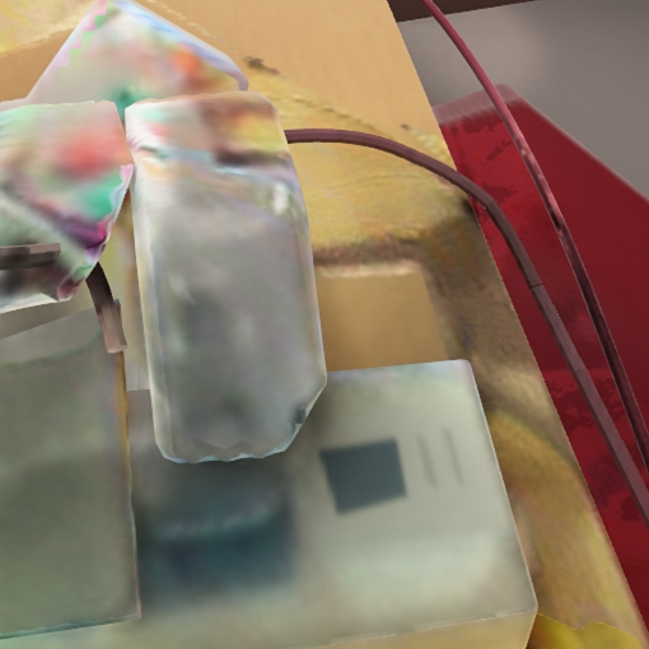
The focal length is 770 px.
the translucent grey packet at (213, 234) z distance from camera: 17.1 cm.
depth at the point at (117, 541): 16.7 cm.
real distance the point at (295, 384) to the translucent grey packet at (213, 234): 3.8 cm.
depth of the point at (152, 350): 16.9 cm.
